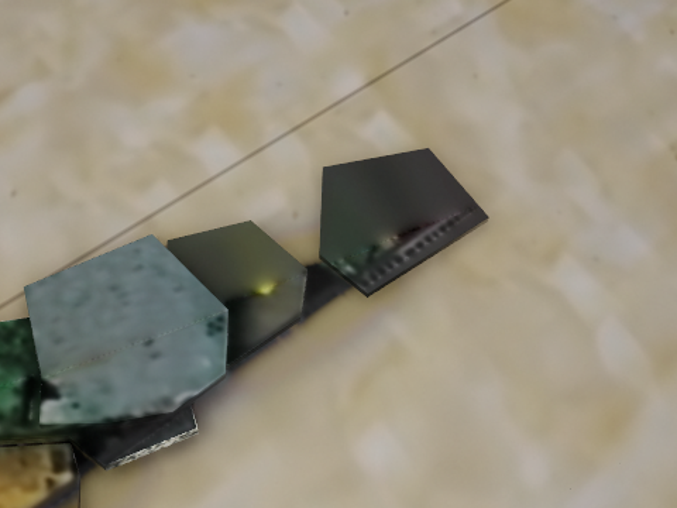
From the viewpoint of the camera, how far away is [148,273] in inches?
18.32

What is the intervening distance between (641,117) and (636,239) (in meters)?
0.079

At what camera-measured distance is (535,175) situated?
51.8 centimetres

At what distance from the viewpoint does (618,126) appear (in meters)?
0.538

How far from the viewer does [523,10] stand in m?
0.579

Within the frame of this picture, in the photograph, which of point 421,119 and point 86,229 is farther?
point 421,119

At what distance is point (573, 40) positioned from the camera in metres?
0.569

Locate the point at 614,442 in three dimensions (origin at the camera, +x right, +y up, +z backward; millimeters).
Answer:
(121, -82, -444)

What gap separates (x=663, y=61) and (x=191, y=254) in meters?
0.285

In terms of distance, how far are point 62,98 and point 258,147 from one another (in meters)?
0.105

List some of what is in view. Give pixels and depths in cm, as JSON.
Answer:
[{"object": "pale blue-green slab", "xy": [138, 350], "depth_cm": 44.3}, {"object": "dark grey pentagonal plate", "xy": [367, 206], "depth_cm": 49.7}]

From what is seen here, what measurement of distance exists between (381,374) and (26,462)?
0.505 ft

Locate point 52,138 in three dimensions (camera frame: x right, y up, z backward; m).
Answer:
(-0.142, 0.057, -0.514)

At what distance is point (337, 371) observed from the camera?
45.5 cm

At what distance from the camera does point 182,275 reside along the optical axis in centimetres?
46.5

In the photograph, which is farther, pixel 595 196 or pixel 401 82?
pixel 401 82

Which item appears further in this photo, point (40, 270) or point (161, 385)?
point (40, 270)

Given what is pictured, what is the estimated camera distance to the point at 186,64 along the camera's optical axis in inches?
21.44
